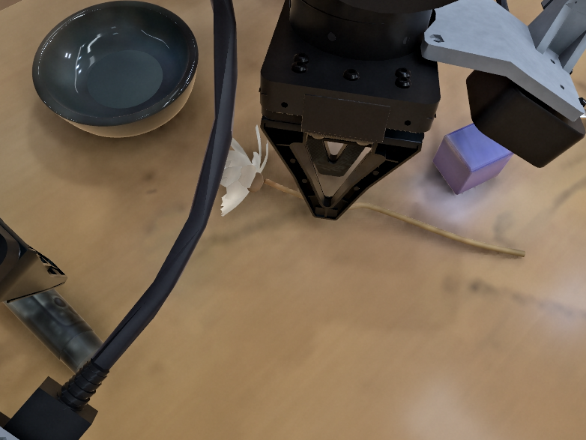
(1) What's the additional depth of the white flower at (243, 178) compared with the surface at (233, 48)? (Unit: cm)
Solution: 12.9
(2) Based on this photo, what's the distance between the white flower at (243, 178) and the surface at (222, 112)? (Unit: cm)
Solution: 12.8
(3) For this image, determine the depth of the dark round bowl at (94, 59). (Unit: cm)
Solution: 31.7
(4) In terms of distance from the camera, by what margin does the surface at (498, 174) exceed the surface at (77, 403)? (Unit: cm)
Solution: 16.5
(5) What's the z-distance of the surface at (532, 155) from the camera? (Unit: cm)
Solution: 20.8
